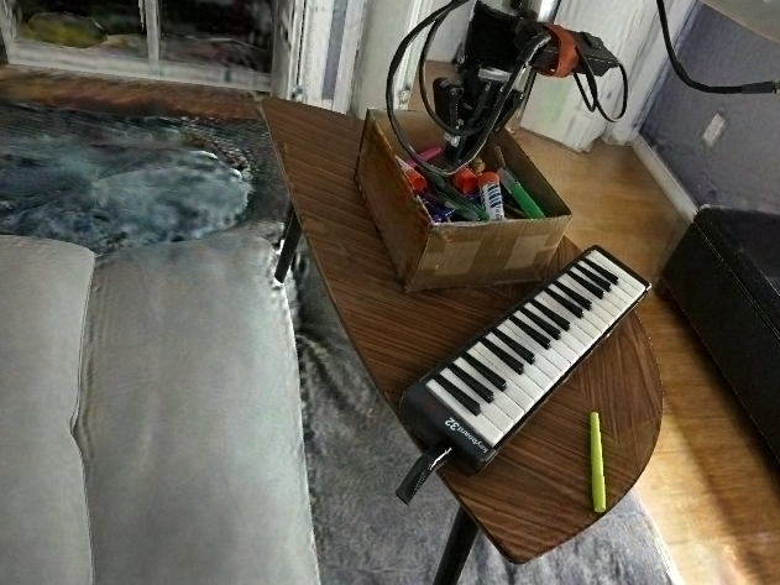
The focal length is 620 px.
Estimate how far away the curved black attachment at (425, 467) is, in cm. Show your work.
Physical span ≈ 6.2 cm
Endpoints: (399, 498), (443, 446)
Apparent span = √((443 - 399)² + (498 - 446)²) = 68 px
Distance = focal length · physical span / apparent span = 620 · 6.2 / 68 = 56.5 cm
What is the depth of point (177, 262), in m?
1.135
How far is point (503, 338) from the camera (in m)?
0.662
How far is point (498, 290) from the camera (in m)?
0.786
